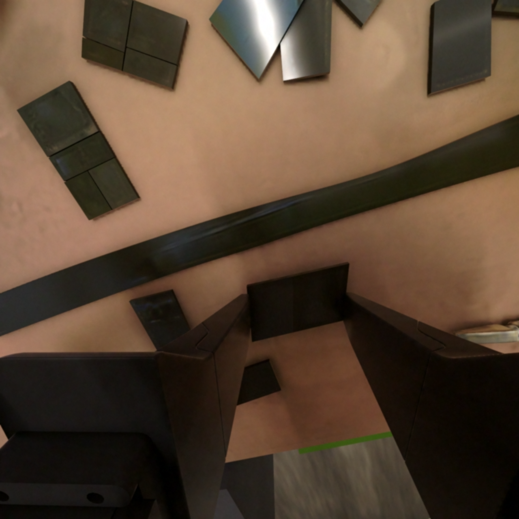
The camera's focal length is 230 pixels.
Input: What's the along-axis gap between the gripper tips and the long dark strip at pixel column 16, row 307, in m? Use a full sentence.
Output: Only counting the approach direction, the long dark strip at pixel column 16, row 307 is forward of the fingertip plane by 0.020 m.
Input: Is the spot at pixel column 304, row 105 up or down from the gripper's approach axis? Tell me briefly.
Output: Go up.
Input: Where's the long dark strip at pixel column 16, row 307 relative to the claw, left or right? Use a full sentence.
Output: The long dark strip at pixel column 16, row 307 lies to the gripper's left.
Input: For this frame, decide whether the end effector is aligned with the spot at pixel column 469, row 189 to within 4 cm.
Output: Nope
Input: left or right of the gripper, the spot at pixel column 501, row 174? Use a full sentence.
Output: The spot at pixel column 501, row 174 lies to the gripper's right.
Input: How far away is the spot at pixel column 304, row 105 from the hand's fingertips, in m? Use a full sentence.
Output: Measured at the fingertips, my distance to the spot at pixel column 304, row 105 is 0.088 m.
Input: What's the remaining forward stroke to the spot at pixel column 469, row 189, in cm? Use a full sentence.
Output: In the pointing direction, the distance still to close between the jaws and the spot at pixel column 469, row 189 is 2.5 cm.
